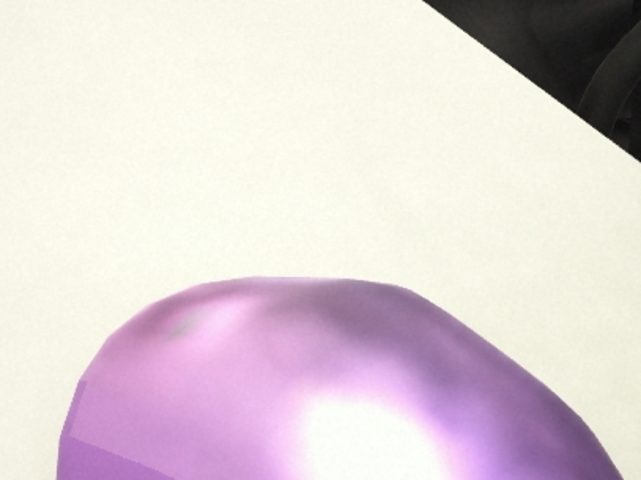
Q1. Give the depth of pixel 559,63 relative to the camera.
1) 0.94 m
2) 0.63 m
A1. 1

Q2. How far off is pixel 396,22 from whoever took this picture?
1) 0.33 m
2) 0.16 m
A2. 1

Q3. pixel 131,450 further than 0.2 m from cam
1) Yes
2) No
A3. 2

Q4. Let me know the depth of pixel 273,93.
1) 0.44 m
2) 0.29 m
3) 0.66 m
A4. 2

